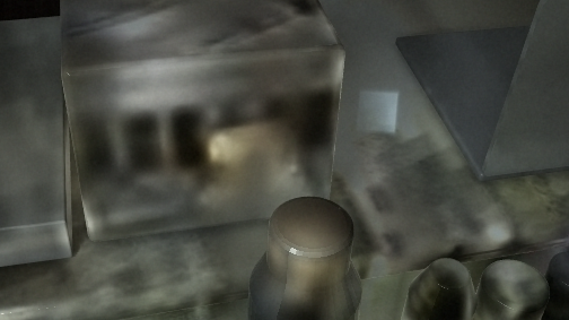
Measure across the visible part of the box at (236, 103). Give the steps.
True span ≈ 18.8 cm
Edge pixels: (67, 116), (340, 96)
Span in pixels = √((340 − 67)² + (116 − 96)²) = 274 px
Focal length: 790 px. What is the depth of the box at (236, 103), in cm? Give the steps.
Depth = focal length × true span ÷ span in pixels = 790 × 18.8 ÷ 274 = 54.2 cm
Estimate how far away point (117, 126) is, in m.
0.534
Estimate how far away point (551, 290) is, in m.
0.614
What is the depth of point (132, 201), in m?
0.580
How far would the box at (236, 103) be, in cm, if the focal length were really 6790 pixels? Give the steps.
Depth = focal length × true span ÷ span in pixels = 6790 × 18.8 ÷ 274 = 465.9 cm
